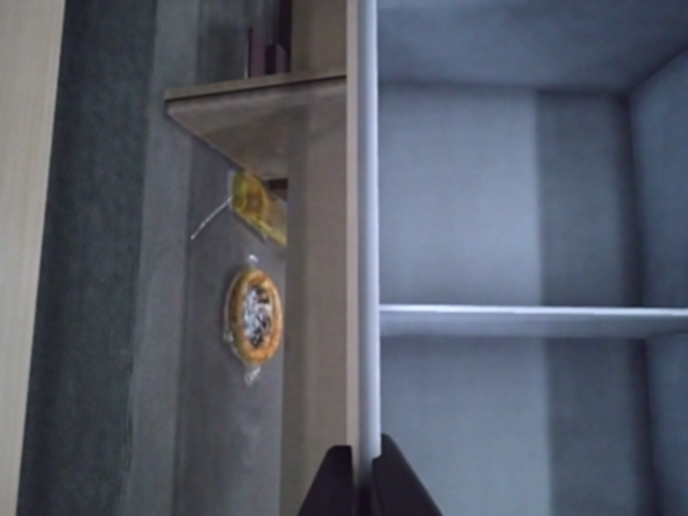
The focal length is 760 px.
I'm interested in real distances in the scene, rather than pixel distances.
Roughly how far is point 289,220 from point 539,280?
4.900ft

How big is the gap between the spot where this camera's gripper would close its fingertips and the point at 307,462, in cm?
148.4

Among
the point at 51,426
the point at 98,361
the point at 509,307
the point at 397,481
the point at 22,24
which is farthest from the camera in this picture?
the point at 98,361

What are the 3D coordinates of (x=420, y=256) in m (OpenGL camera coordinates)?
(0.018, 0.000, -0.179)

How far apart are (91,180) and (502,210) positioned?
1431 millimetres

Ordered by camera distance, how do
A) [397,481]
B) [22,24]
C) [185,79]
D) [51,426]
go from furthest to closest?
[185,79]
[51,426]
[22,24]
[397,481]

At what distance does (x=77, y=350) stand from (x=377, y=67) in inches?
54.09

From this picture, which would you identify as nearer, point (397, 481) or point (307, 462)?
point (397, 481)

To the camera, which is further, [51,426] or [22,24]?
[51,426]

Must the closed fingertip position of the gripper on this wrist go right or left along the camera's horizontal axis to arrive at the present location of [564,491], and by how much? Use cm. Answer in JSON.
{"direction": "right", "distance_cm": 4.8}

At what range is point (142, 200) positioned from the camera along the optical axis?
1.667 meters

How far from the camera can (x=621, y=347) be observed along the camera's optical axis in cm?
18.1

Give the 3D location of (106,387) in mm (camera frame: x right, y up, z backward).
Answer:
(-470, -257, -1511)

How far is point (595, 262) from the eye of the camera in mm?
184

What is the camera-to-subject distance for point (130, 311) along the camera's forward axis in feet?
5.256

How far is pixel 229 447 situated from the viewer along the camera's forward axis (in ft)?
6.534

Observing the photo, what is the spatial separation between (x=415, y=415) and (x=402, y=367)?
1.1 cm

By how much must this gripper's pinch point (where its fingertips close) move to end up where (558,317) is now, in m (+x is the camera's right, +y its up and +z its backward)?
(0.035, 0.021, -0.020)

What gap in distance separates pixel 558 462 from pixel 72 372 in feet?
4.493

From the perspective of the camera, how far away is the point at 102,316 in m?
1.511

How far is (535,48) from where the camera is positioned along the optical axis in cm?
16.7

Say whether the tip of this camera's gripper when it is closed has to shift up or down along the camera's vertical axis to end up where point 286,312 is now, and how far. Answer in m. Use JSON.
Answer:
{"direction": "down", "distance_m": 0.084}

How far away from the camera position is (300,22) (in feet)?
5.754

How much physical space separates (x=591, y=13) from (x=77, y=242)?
4.639 ft

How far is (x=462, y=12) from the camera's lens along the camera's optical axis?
15.1cm

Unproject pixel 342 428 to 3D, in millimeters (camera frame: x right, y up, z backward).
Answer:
(-3, -343, -1534)

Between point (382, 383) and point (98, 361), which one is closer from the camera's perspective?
point (382, 383)
